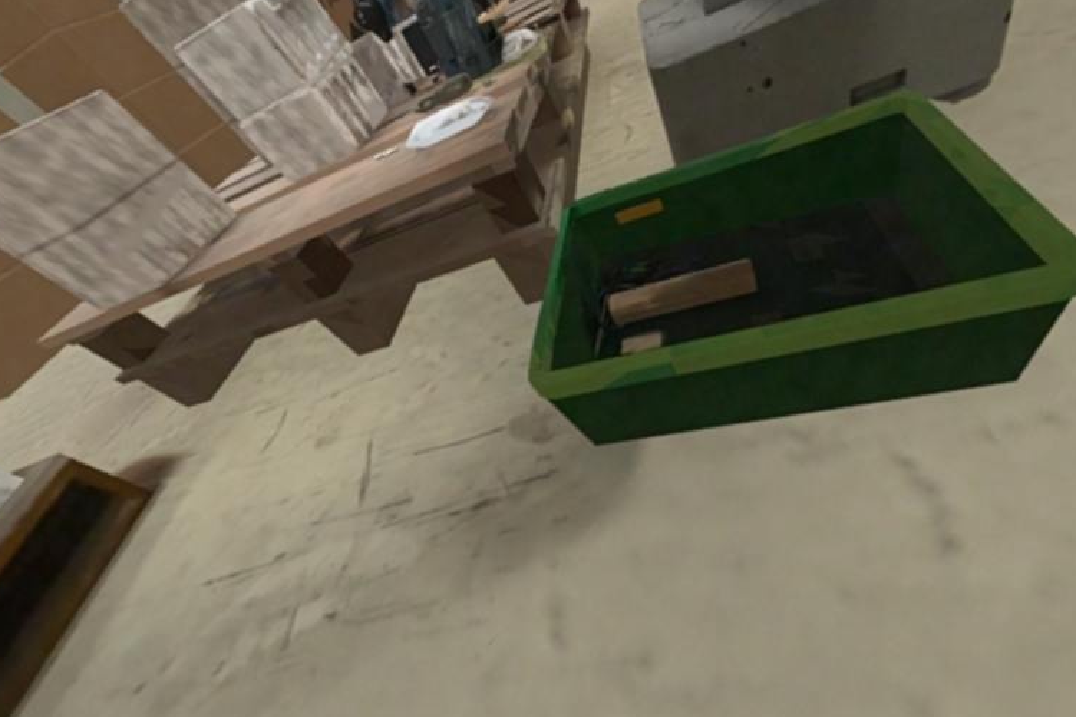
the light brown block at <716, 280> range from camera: 0.554m
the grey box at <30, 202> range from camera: 0.669m
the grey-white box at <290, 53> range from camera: 0.796m
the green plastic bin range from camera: 0.409m
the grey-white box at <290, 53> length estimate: 0.270m
